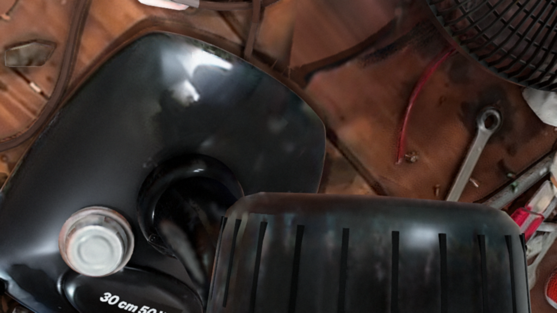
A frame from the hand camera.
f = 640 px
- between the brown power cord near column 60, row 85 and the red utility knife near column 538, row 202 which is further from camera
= red utility knife
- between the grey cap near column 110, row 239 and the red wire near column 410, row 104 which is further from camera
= red wire
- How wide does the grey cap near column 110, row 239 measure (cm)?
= 4.9
